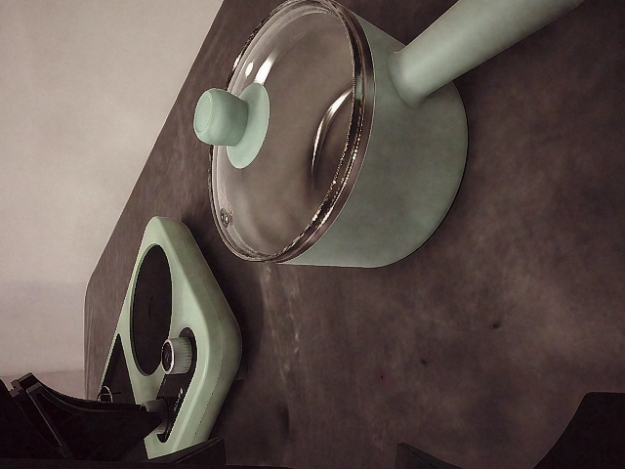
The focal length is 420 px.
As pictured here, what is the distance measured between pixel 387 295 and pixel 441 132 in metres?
0.116

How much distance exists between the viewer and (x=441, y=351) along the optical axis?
0.831ft

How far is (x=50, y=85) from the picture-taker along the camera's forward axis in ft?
2.028

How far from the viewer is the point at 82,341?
1402 millimetres

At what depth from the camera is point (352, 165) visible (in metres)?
0.198

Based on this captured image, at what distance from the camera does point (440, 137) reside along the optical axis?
232 millimetres

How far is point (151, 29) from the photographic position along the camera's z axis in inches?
23.19

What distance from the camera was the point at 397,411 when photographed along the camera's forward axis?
0.274 m

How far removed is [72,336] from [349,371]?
1325mm

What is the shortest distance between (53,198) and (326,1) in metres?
0.783

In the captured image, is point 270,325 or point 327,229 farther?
point 270,325

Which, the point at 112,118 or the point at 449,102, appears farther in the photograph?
the point at 112,118

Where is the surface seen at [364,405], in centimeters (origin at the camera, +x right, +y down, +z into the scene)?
(3.7, 12.0, 29.7)

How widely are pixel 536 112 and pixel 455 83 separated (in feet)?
0.194

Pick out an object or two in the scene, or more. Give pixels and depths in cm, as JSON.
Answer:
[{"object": "mint green pot", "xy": [411, 180], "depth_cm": 22.5}, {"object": "clear pot lid", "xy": [279, 96], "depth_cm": 22.2}]

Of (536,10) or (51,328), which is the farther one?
(51,328)

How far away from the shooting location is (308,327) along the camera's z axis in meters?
0.356

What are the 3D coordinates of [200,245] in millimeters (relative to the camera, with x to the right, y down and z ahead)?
(-145, 15, 549)
